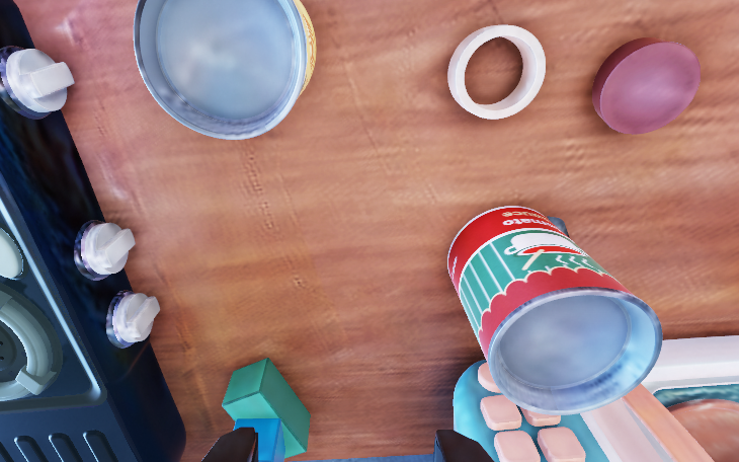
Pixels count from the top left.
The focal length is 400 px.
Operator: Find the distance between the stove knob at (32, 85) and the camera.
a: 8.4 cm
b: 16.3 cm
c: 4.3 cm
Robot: b: 16.3 cm
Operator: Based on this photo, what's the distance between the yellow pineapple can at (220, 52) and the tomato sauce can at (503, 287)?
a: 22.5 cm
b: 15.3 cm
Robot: b: 15.3 cm
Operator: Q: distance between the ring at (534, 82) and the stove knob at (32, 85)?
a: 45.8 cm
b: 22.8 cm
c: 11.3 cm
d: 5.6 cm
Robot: b: 22.8 cm
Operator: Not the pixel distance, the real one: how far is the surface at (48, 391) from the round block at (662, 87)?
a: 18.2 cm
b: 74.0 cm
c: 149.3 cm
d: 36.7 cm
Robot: d: 36.7 cm
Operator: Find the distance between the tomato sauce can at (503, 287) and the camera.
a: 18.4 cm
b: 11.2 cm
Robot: a: 18.4 cm
